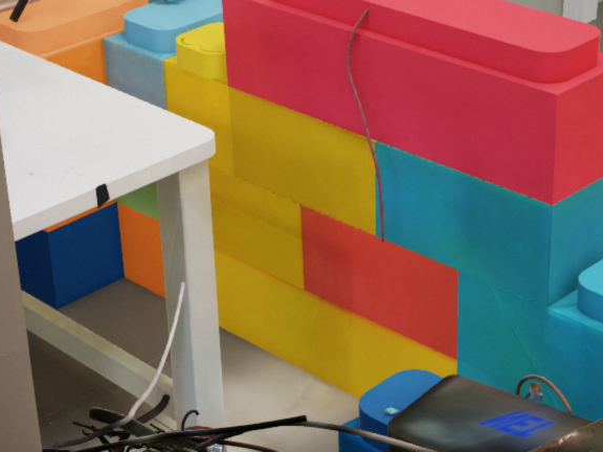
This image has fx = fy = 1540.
> Checking: how far is the block near x=487, y=224 from my camera right now (metres)?
2.04 meters
> What's the z-distance of the spot at x=242, y=177 from the camera (metres)?
2.38 meters
> I'd like to know which is nearer the camera: the spot at x=278, y=230 or the spot at x=568, y=339.
The spot at x=568, y=339
> Estimate the true distance between the spot at x=242, y=177 and the block near x=487, y=224. Measure in metres.
0.49 meters
> Report the depth value at the spot at x=53, y=174. Measure in metres.
1.85 meters
> Checking: how far is the spot at x=35, y=81 from my camera right now (metres)?
2.11 meters
> Is the separation between the spot at x=264, y=6 and the camera under 1 meter?
No
